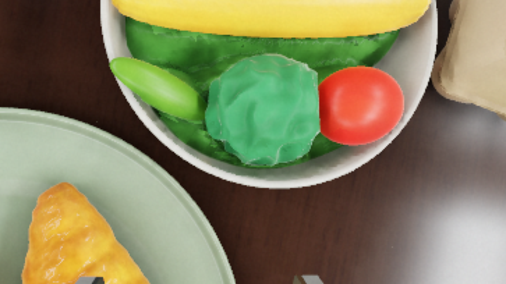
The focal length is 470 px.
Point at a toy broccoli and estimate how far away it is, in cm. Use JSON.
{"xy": [250, 93], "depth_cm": 20.9}
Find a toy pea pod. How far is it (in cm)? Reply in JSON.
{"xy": [163, 99], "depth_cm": 21.7}
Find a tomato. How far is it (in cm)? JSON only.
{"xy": [365, 113], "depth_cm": 22.0}
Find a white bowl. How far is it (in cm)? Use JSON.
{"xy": [418, 39], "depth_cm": 24.6}
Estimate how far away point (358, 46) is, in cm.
25.2
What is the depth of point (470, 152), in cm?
31.2
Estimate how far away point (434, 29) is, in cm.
23.8
